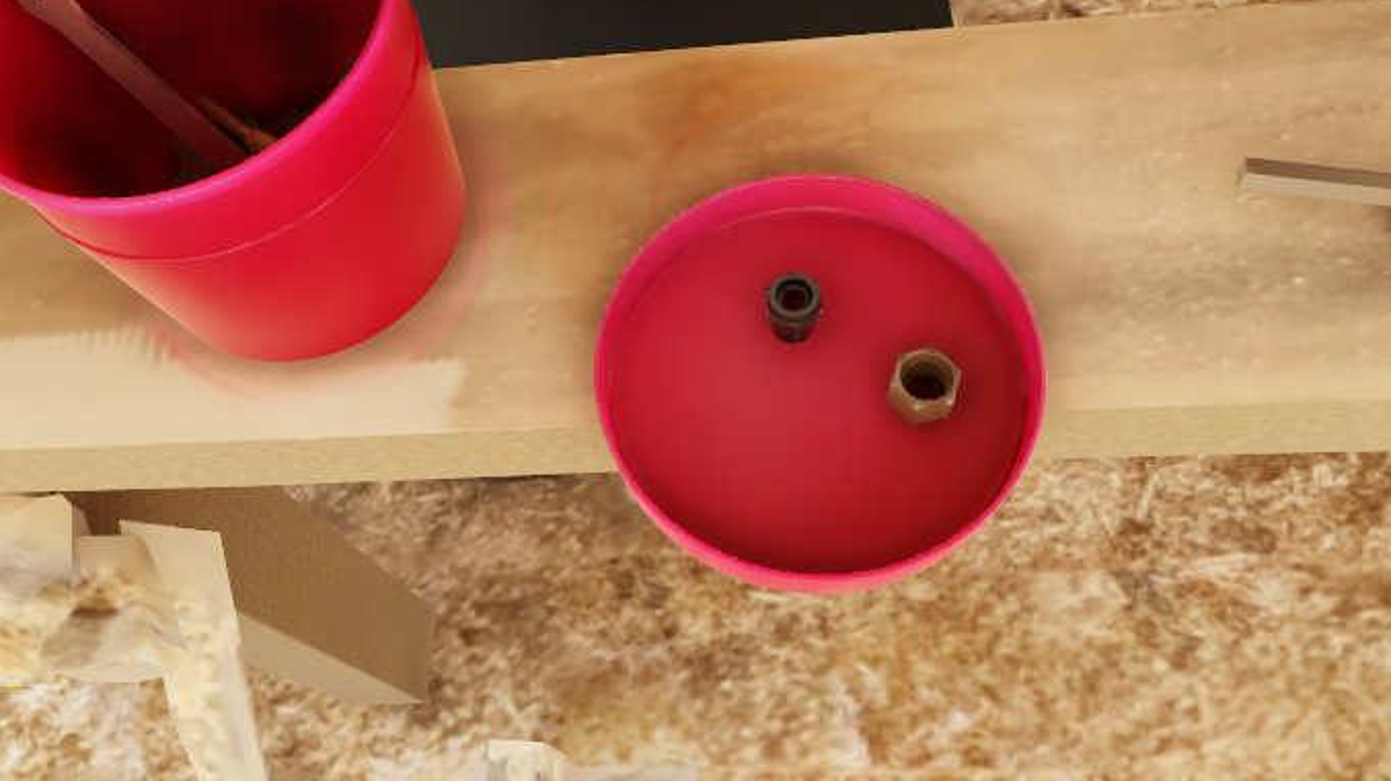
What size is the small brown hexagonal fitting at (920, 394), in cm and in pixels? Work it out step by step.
Real size ≈ 2.1 cm
Endpoints: (913, 423), (934, 348)
Apparent size = √((934 - 913)² + (423 - 348)²) = 78 px
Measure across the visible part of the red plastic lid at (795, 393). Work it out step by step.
Real size ≈ 12.1 cm
Endpoints: (624, 479), (1018, 282)
Apparent size = √((1018 - 624)² + (479 - 282)²) = 441 px
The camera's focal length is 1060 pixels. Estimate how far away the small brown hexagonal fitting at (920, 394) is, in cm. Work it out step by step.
Distance from the camera = focal length × real size / apparent size = 1060 × 2.1 / 78 = 28.5 cm
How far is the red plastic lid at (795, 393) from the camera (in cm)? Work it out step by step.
Distance from the camera = focal length × real size / apparent size = 1060 × 12.1 / 441 = 29.1 cm
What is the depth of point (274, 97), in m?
0.360
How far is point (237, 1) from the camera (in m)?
0.327
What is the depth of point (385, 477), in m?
0.348
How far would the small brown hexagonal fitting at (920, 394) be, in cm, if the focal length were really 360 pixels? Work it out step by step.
Distance from the camera = focal length × real size / apparent size = 360 × 2.1 / 78 = 9.7 cm
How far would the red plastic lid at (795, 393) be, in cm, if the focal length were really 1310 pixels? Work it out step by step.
Distance from the camera = focal length × real size / apparent size = 1310 × 12.1 / 441 = 35.9 cm
